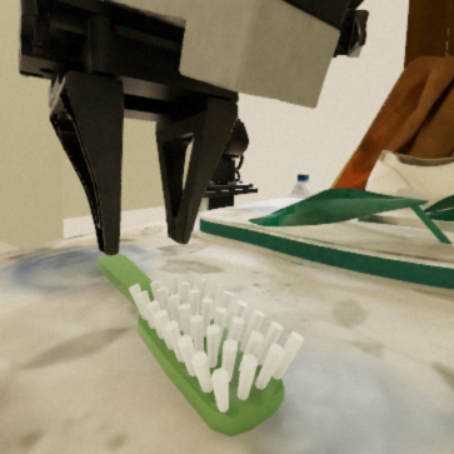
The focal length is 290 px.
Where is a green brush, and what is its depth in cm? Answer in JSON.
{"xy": [186, 350], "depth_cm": 7.7}
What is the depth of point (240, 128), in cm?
67.2
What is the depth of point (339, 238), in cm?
21.1
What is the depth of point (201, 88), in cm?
13.2
